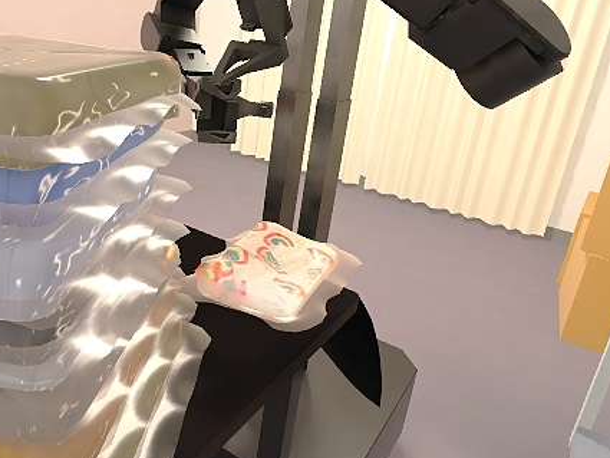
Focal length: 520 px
**Question:** The spot at column 398, row 430 and the bagged patterned garment at column 254, row 280: which is further from the camera? Format: JSON
**Answer:** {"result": "spot at column 398, row 430"}

**Question:** Is the spot at column 261, row 250 in excess of 100cm from the lens? Format: JSON
**Answer:** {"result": false}

**Question:** Please determine how far apart the bagged patterned garment at column 254, row 280 and the spot at column 323, row 198 are. (Unit: centimetres) Format: JSON
**Answer:** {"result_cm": 46.3}

**Question:** Could you tell me how far apart the spot at column 319, row 455 and the spot at column 332, row 89 really are? (Unit: centimetres) Format: JSON
**Answer:** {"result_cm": 75.3}

